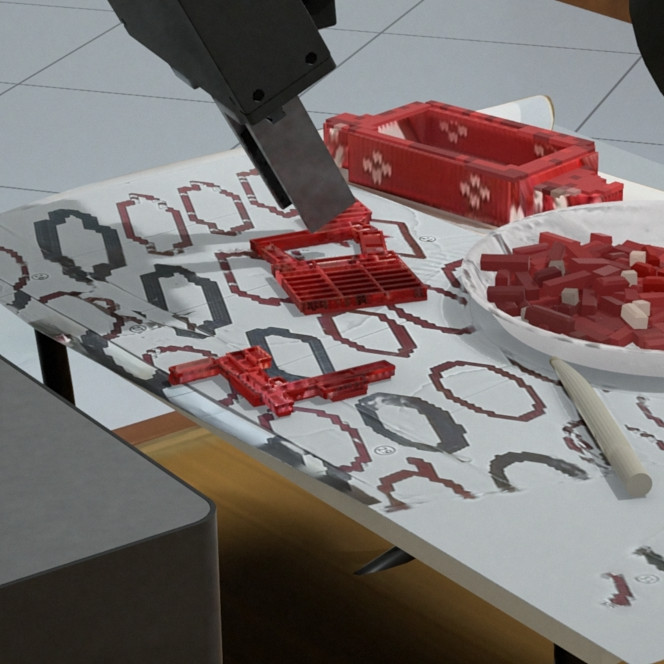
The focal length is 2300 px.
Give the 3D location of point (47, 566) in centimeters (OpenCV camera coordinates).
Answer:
(-7.8, 6.4, 62.6)

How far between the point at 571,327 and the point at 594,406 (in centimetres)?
8.2

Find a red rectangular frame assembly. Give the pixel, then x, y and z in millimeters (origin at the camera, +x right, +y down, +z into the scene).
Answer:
(517, 159), at (92, -85, 1137)

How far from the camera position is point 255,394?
89.2cm

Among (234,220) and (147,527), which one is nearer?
(147,527)

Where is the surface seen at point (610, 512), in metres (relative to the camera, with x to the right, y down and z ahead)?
(0.098, 0.064, 0.809)

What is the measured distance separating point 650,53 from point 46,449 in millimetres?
311

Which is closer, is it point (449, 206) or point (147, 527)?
point (147, 527)

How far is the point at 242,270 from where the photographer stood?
3.387 feet

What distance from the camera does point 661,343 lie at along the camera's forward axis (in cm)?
93.0

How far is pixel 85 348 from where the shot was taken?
954 millimetres

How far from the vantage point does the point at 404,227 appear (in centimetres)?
108.1

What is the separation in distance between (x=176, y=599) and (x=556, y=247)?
394 mm

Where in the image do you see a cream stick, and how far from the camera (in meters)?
[639, 478], 0.816 meters

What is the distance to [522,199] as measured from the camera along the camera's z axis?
106.8 centimetres

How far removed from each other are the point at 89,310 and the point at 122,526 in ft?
1.162

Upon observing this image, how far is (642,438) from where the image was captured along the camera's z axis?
0.864 metres

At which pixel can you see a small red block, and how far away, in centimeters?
(517, 296), 97.1 centimeters

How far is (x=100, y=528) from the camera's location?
25.44 inches

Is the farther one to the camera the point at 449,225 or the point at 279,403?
the point at 449,225
